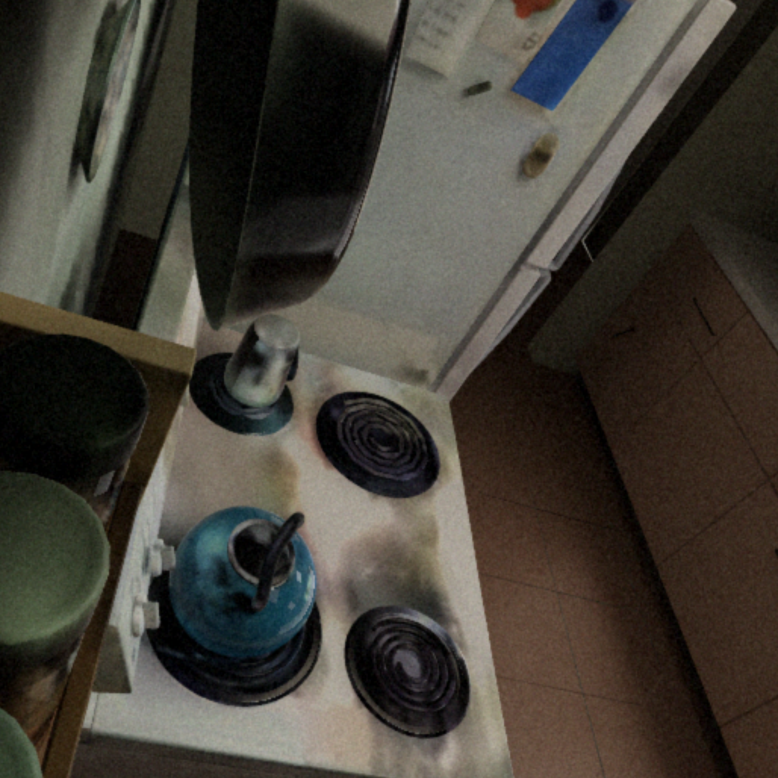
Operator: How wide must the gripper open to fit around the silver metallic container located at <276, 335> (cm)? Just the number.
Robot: 11.2
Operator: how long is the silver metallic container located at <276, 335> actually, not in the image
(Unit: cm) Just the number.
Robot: 15.8
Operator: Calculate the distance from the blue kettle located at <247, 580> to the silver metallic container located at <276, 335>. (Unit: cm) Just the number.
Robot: 44.0
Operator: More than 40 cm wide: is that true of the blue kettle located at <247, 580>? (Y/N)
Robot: N.
